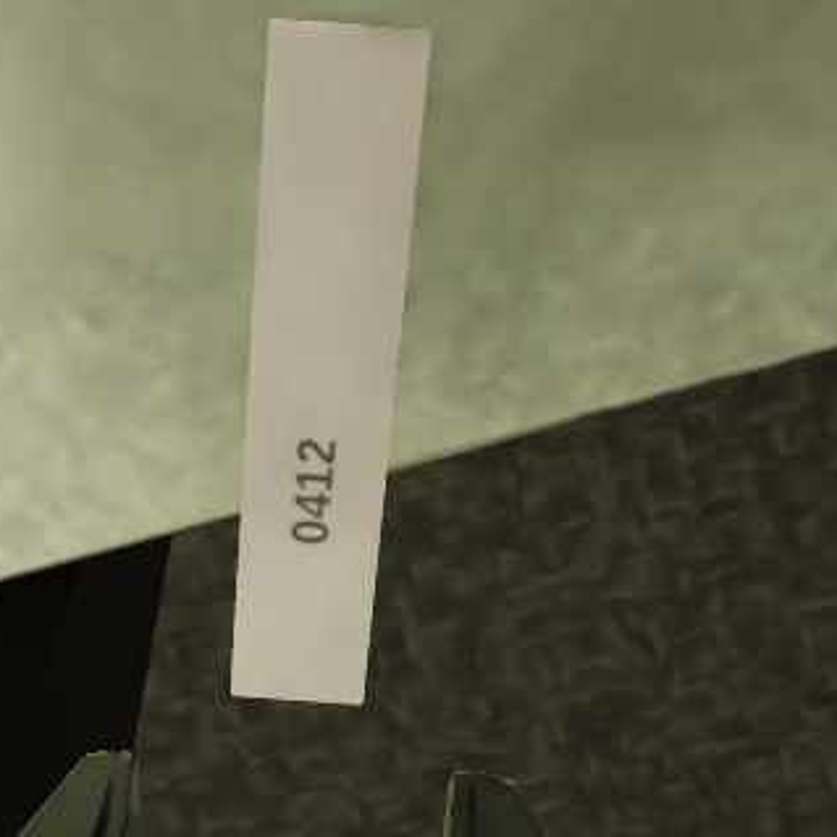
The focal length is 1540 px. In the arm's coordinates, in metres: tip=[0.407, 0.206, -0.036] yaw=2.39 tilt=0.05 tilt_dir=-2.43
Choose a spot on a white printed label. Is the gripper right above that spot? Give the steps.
White printed label: at (308, 604)
Spot straight below the gripper: (296, 533)
Gap right in the image ~ 0.002 m
Gap up in the image ~ -0.008 m
Image right, in the arm's axes = (cos(yaw), sin(yaw)) = (cos(2.39), sin(2.39)) = (-0.731, 0.683)
Image up, in the arm's axes = (-sin(yaw), cos(yaw)) = (-0.683, -0.731)
Move = gap right * image right + gap up * image up = 0.002 * (-0.731, 0.683) + (-0.008) * (-0.683, -0.731) = (0.004, 0.007) m
Target = tip + move = (0.407, 0.206) + (0.004, 0.007) = (0.411, 0.213) m
Length of the move = sqrt(0.004**2 + 0.007**2) = 0.008 m
Lined up (within 0.02 m)? 0.008 < 0.02, so yes
